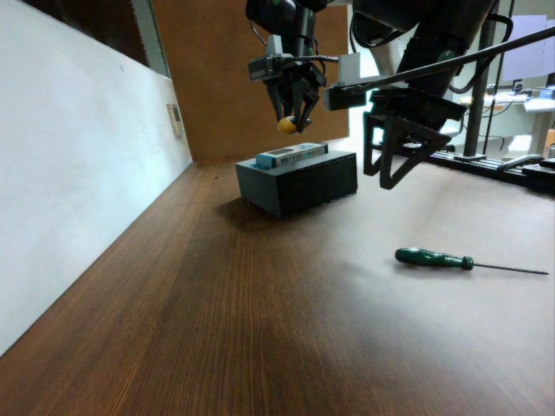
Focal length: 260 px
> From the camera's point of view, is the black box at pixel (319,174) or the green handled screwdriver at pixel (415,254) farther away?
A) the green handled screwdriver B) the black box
B) the black box
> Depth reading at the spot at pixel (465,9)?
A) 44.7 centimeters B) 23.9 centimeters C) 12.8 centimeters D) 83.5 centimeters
B) 23.9 centimeters
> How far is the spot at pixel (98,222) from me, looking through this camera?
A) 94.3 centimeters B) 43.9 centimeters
B) 43.9 centimeters
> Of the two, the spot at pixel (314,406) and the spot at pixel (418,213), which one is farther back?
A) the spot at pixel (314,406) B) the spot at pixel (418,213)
B) the spot at pixel (418,213)
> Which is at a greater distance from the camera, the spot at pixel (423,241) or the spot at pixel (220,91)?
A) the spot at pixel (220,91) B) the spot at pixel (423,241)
A) the spot at pixel (220,91)
